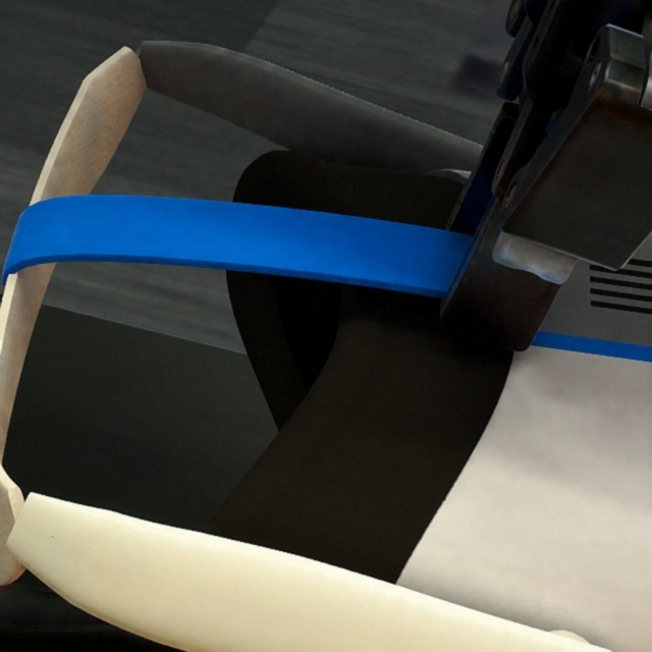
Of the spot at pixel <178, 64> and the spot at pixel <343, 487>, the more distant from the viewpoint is the spot at pixel <178, 64>.
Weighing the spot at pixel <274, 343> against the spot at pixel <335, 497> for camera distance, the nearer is the spot at pixel <335, 497>.
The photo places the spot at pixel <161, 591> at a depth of 0.53m.
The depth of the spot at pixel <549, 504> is 0.56m.
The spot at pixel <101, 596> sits 0.53m from the camera.
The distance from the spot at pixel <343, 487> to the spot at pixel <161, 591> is 0.05m.
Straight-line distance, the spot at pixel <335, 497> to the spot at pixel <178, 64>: 0.17m.
